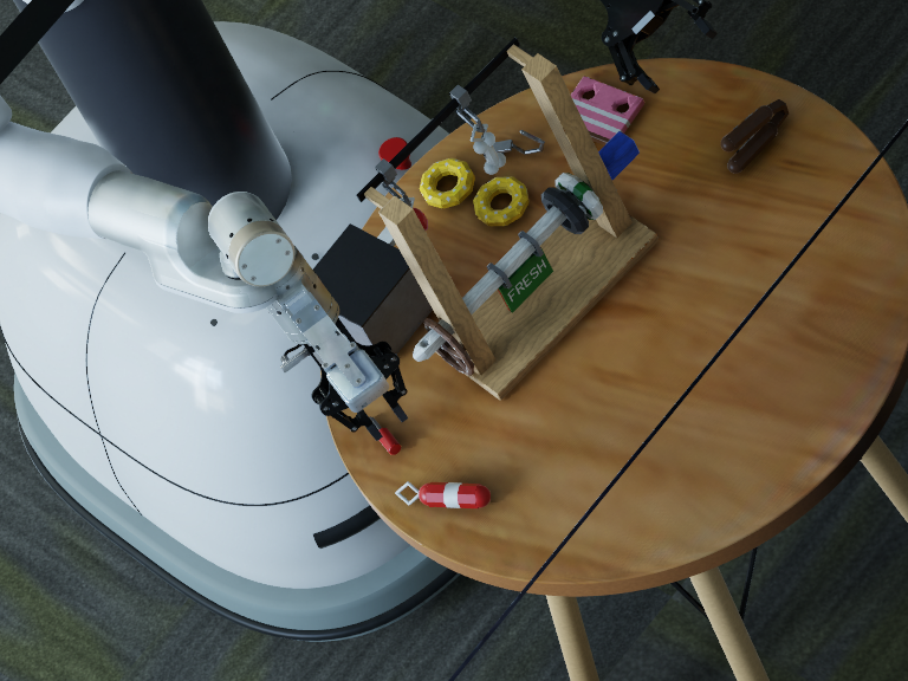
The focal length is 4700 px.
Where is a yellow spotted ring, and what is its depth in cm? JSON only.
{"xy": [447, 196], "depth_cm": 464.4}
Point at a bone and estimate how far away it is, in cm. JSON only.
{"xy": [494, 157], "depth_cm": 444.2}
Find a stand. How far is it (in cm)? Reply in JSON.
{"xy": [525, 343], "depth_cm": 452.2}
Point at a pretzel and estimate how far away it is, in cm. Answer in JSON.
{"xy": [458, 352], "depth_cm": 444.8}
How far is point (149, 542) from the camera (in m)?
5.38
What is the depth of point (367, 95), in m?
5.22
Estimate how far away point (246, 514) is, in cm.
517.9
